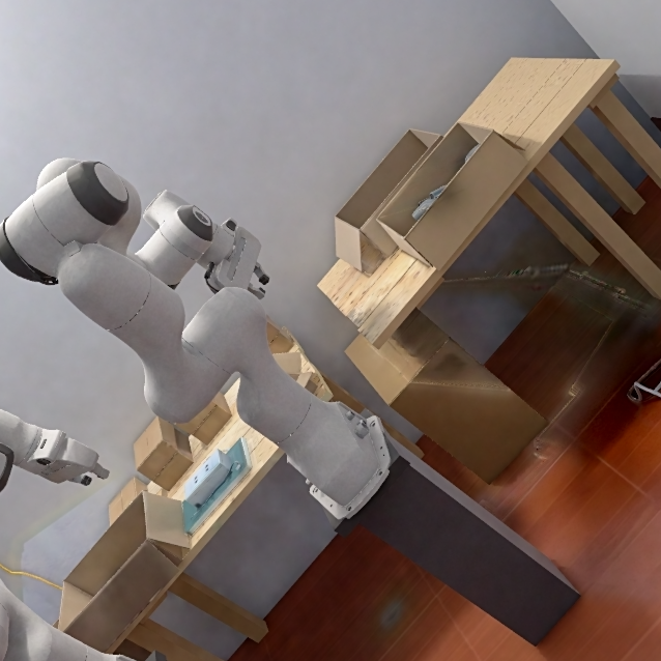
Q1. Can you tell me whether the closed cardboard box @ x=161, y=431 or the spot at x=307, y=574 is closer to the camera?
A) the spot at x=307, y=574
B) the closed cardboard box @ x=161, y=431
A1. B) the closed cardboard box @ x=161, y=431

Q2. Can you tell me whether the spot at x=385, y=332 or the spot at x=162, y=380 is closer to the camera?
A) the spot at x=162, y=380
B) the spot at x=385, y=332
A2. A) the spot at x=162, y=380

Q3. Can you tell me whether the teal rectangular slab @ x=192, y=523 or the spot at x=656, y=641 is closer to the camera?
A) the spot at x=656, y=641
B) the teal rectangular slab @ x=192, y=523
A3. A) the spot at x=656, y=641

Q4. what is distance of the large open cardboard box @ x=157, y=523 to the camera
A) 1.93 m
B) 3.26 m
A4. A) 1.93 m

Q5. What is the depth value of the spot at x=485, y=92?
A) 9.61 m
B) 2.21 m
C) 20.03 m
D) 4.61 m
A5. B) 2.21 m

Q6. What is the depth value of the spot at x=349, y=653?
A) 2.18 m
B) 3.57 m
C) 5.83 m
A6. A) 2.18 m

